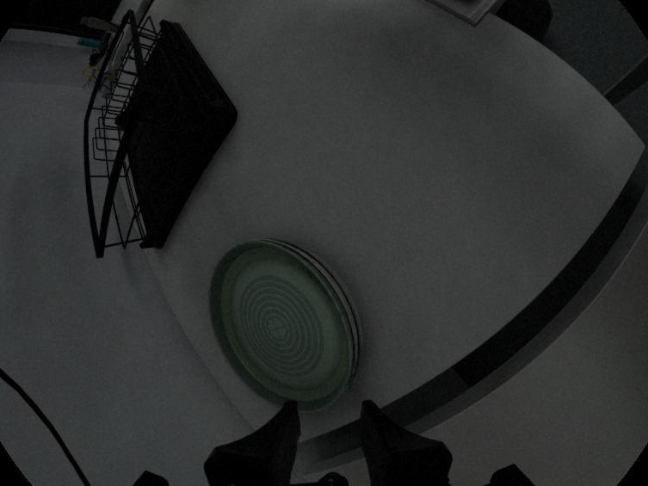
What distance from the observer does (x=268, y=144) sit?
0.26 metres

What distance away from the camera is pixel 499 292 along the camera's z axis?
168 mm

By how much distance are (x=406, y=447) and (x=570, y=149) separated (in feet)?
0.71

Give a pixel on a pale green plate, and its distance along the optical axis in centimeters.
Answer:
[282,329], 25.0 centimeters

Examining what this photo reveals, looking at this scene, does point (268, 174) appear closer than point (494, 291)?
No

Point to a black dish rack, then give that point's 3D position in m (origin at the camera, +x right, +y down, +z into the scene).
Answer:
(142,86), at (-0.177, -0.152, 0.180)

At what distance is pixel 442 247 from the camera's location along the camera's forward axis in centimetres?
18.9

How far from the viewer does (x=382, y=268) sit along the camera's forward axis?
0.710ft

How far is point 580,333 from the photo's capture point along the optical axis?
0.13m

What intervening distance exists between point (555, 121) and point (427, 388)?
2.652 feet

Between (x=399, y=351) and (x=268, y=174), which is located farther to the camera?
(x=268, y=174)

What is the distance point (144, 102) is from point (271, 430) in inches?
11.08

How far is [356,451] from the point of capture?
278 millimetres

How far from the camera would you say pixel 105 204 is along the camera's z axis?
0.831 ft

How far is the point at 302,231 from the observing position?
253mm

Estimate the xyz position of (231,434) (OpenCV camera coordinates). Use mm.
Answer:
(-145, 303, 320)

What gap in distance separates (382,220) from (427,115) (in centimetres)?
9.5

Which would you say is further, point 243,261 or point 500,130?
point 243,261

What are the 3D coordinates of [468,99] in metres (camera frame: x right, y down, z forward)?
(0.113, -0.112, 0.162)
